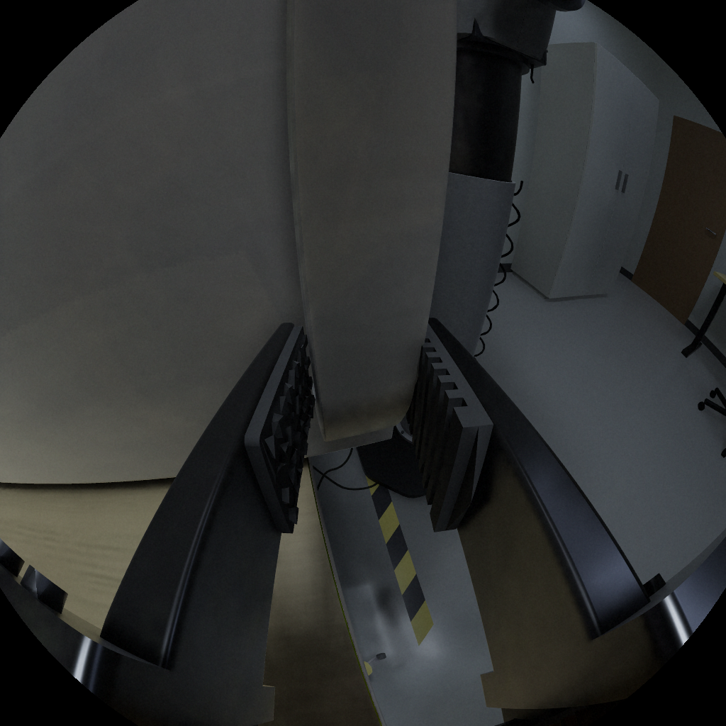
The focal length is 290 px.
Question: Quick one: depth of the surface at (43, 416)? (in inches) No need to be exact.
Answer: 3 inches

Question: Quick one: depth of the surface at (118, 495)? (in inches) No need to be exact.
Answer: 5 inches

Question: Quick one: depth of the surface at (59, 407)? (in inches) No need to be exact.
Answer: 3 inches

Question: Quick one: depth of the surface at (56, 347)? (in inches) No need to be exact.
Answer: 2 inches

